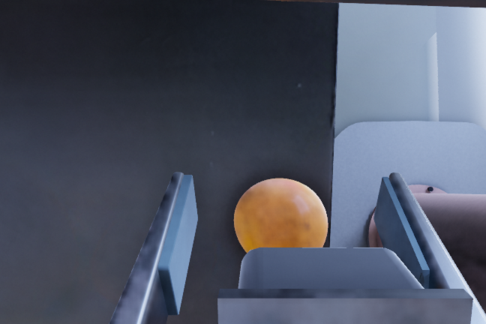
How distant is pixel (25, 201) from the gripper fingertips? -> 14.9 centimetres
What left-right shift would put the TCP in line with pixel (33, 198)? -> 13.1 centimetres to the left
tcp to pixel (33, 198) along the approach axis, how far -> 4.8 centimetres
